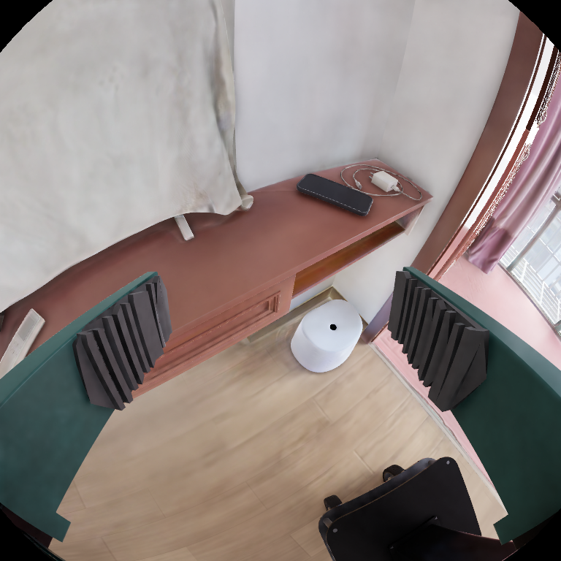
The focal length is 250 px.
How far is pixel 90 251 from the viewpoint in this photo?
0.344m

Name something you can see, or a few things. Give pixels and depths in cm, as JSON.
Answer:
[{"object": "small white round stool", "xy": [324, 352], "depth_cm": 89.7}, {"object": "white charger plug", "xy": [386, 182], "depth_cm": 54.8}, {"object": "black phone", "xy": [318, 189], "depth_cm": 51.7}]

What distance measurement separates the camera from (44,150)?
196mm

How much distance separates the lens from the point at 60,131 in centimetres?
19.7

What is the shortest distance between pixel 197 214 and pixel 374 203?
0.389m

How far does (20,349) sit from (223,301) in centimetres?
37.7

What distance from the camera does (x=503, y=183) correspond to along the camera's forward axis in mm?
633

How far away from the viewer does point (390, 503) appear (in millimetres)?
445

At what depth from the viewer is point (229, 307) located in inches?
14.19

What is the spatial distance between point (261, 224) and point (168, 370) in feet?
1.037

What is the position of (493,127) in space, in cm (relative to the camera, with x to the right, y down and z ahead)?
(47.3, -34.0, 33.2)

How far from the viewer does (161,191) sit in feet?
1.209

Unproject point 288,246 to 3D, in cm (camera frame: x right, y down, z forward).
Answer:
(1.4, -5.8, 42.3)

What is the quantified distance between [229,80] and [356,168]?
445 mm

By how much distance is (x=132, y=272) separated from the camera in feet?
1.216

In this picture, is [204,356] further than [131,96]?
Yes

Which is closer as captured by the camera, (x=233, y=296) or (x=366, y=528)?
(x=233, y=296)

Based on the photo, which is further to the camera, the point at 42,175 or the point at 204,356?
the point at 204,356
